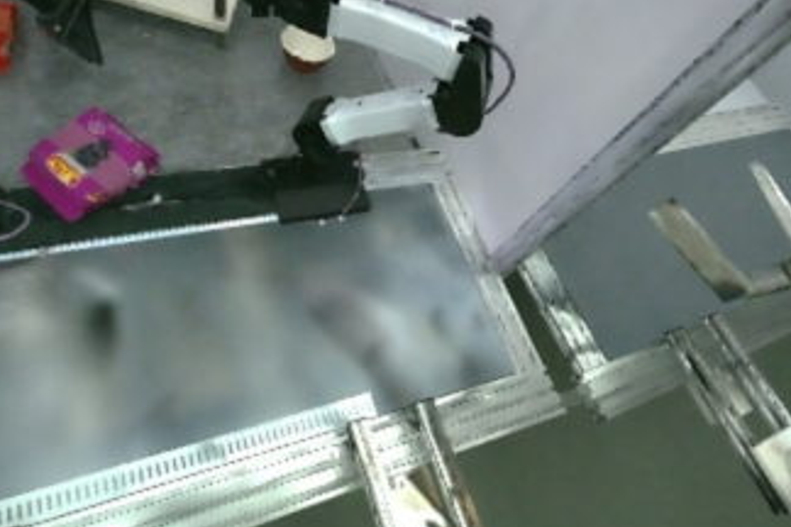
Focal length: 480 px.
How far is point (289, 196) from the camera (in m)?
0.89
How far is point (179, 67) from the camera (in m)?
0.99
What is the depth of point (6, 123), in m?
0.84
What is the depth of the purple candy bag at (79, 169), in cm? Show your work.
Physical size ≈ 17.7 cm
Edge pixels: (42, 195), (133, 134)
Apparent size = √((133 - 42)² + (195 - 134)²) = 110 px
Depth = focal length × physical size / apparent size = 480 × 17.7 / 110 = 77.2 cm
